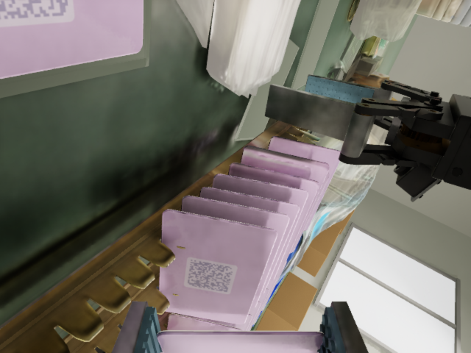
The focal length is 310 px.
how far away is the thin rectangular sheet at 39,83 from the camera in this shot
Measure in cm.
10.1
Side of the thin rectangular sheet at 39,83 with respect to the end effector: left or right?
left
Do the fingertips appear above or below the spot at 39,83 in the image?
below
